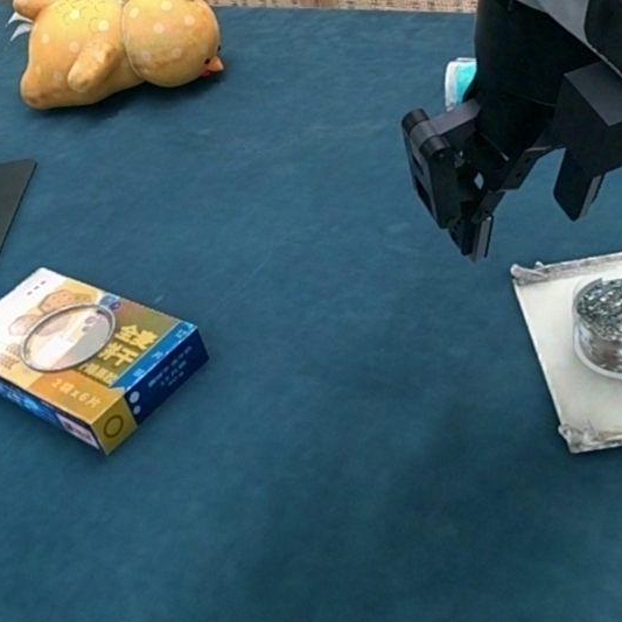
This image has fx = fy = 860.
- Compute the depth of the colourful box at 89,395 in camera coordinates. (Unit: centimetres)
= 50.1
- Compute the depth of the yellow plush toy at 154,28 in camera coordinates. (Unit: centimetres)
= 79.3
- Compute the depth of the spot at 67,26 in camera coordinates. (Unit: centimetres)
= 81.3
